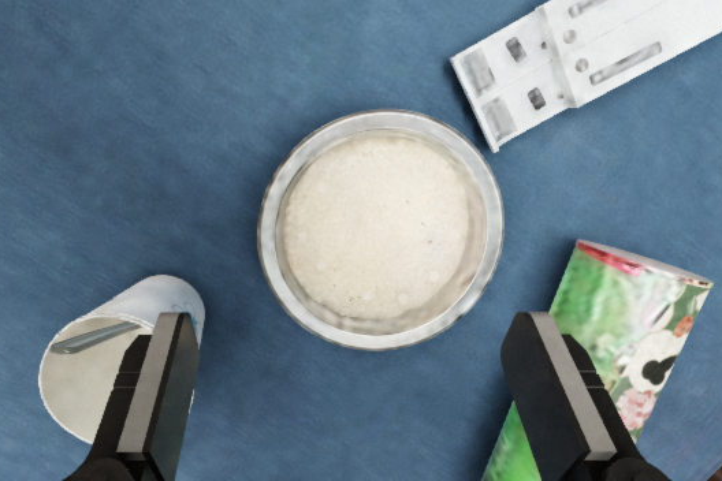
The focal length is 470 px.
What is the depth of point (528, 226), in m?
0.298
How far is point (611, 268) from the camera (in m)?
0.250
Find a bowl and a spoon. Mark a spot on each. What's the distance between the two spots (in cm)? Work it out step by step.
Bowl: pixel (380, 146), depth ≈ 26.1 cm
Spoon: pixel (74, 346), depth ≈ 17.0 cm
Offset across the image ≈ 15.3 cm
Depth offset = 26.1 - 17.0 = 9.1 cm
Distance = √(offset across the image² + depth offset²) = √(15.3² + 9.1²) = 17.8 cm
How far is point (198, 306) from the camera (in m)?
0.291
